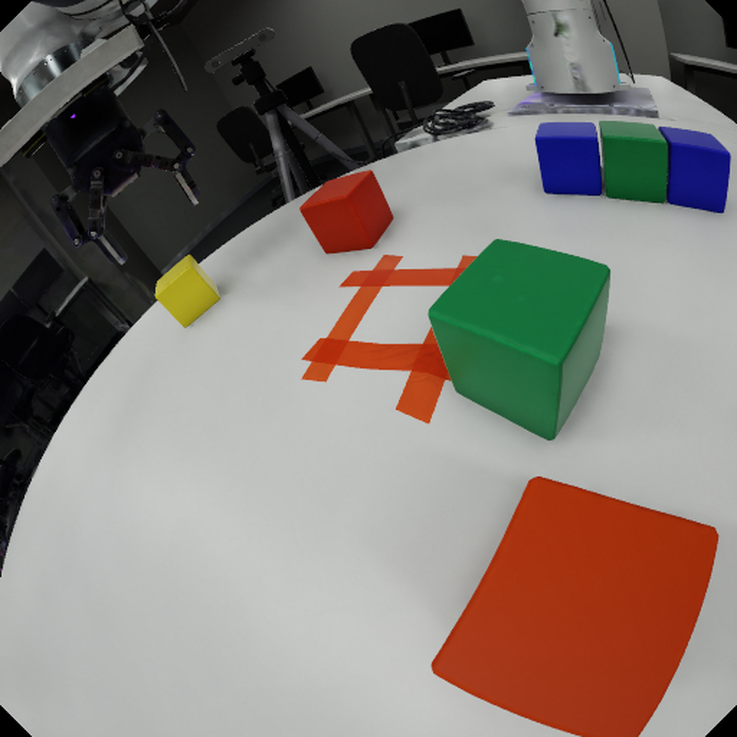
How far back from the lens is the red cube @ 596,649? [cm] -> 3.8 centimeters
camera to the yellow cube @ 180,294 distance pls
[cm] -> 29.7 centimeters
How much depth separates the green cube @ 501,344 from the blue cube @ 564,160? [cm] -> 9.5 centimeters
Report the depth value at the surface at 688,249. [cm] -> 13.5 centimeters
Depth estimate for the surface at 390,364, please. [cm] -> 17.4 centimeters
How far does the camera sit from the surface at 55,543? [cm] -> 19.8 centimeters
